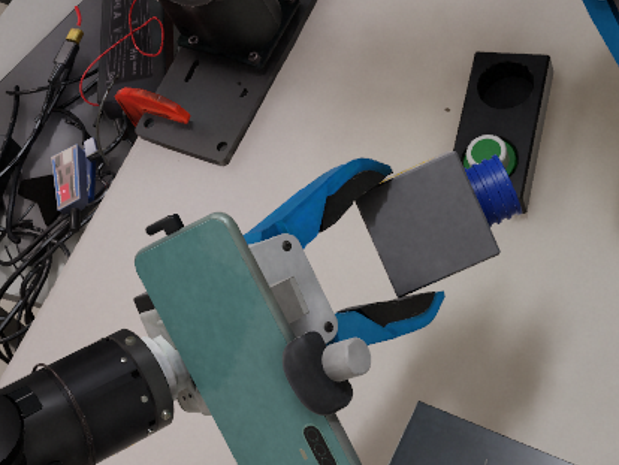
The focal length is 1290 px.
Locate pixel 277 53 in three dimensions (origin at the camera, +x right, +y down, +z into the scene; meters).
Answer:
(-0.029, -0.162, 1.157)

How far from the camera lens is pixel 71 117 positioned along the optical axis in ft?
4.162

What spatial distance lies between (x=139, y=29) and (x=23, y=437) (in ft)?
2.281

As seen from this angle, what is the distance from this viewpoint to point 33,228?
123.1 cm

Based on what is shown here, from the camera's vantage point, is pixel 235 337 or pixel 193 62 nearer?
pixel 235 337

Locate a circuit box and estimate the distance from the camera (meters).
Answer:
(69, 195), 1.204 meters

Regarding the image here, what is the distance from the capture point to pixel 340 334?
74.8 centimetres

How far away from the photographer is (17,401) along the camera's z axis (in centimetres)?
64.2

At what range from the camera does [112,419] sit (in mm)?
655

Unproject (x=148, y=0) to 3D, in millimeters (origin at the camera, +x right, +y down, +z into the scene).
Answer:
(-160, -230, 1274)

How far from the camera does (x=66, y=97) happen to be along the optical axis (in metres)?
1.293

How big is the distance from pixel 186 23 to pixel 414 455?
516 millimetres

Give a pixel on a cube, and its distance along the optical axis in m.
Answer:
(441, 239), 0.794 m

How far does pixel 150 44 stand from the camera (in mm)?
1249

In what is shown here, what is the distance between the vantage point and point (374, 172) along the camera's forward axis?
2.563 ft

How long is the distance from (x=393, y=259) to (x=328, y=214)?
6.2 centimetres

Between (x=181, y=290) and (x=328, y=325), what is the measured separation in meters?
0.120
